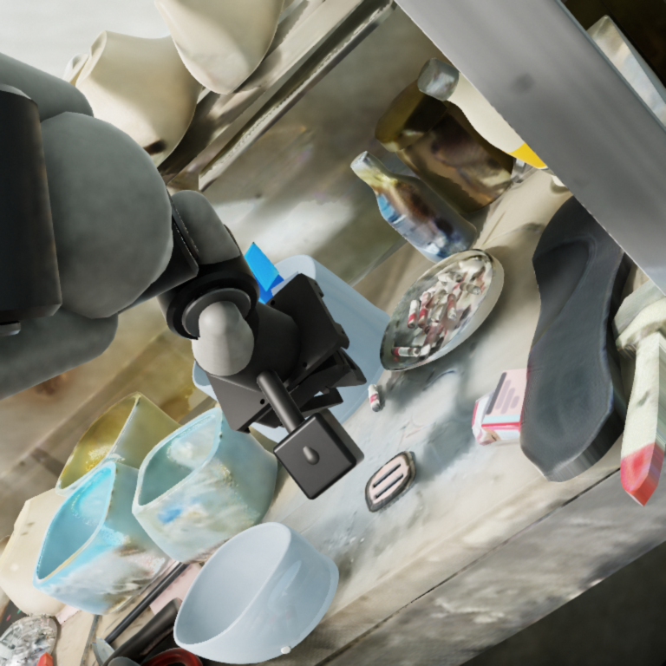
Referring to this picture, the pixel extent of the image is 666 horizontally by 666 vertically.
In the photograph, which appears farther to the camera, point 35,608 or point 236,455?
point 35,608

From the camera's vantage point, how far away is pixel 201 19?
2.051 feet

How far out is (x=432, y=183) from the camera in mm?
871

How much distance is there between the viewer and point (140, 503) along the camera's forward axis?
2.732 ft

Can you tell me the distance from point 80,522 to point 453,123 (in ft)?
1.624

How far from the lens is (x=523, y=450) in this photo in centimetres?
60.6

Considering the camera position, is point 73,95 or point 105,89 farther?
point 105,89

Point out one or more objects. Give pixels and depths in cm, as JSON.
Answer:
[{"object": "round open container", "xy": [291, 584], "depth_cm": 65.6}]

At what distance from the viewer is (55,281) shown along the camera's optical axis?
284 mm

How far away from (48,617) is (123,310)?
539 mm

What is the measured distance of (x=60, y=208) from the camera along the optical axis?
311 millimetres

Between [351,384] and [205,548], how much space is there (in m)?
0.191

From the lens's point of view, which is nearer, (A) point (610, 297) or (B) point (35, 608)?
(A) point (610, 297)

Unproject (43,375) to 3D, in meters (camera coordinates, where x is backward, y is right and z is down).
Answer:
(-0.322, -0.091, 0.013)

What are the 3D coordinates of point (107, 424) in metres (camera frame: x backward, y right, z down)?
(-1.039, -0.228, 0.093)

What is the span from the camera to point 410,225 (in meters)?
0.842

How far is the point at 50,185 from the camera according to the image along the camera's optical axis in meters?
0.311

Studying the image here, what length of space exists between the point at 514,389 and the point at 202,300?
0.692ft
